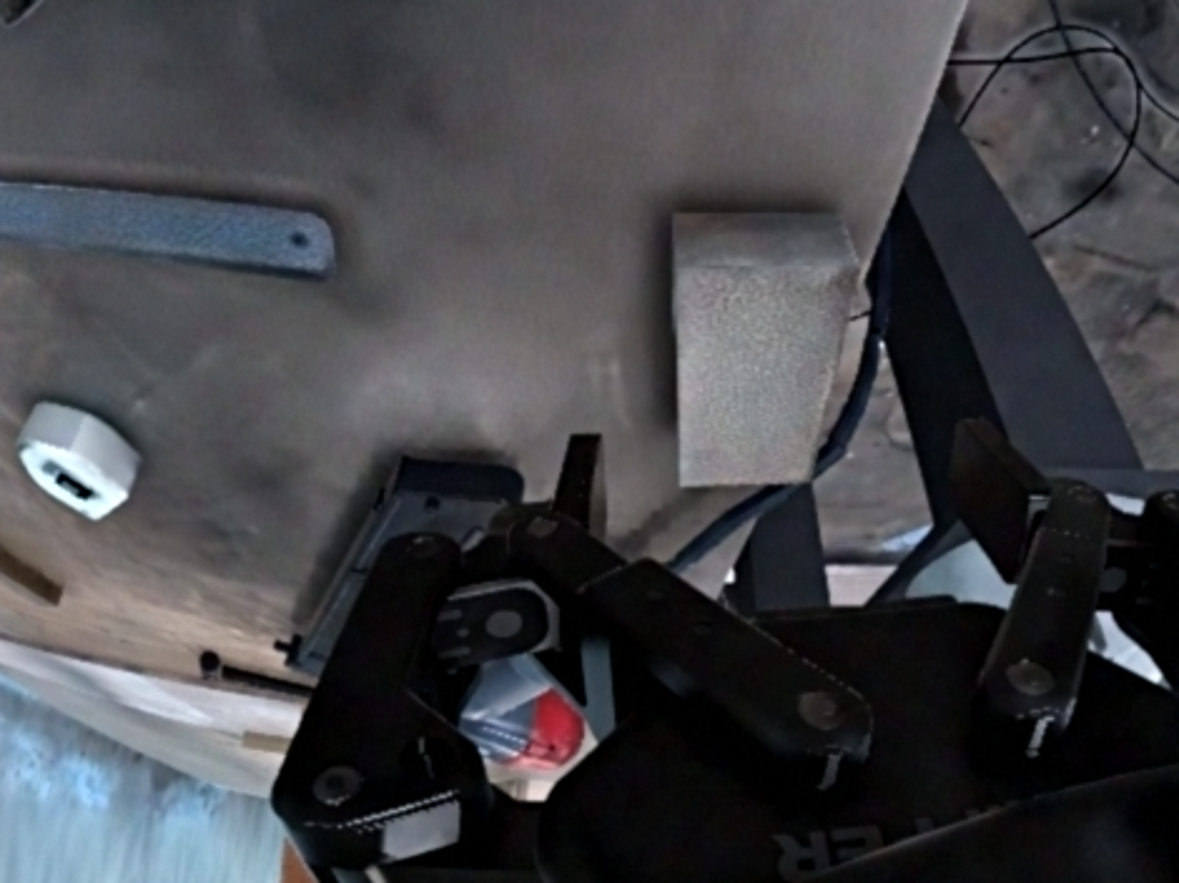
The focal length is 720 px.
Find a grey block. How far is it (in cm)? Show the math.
Pixel: (768, 304)
Edges: (675, 350), (842, 345)
Span in the image = √((842 − 675)² + (350 − 345)²) = 167 px
Actual span ≈ 5.4 cm
Distance = focal length × actual span ÷ span in the image = 720 × 5.4 ÷ 167 = 23.3 cm
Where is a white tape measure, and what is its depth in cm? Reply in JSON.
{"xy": [84, 447], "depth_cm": 28.7}
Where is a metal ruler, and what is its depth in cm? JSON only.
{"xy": [36, 216], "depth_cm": 20.2}
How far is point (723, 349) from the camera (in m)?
0.227
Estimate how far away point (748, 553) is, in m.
1.035
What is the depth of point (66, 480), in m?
0.293
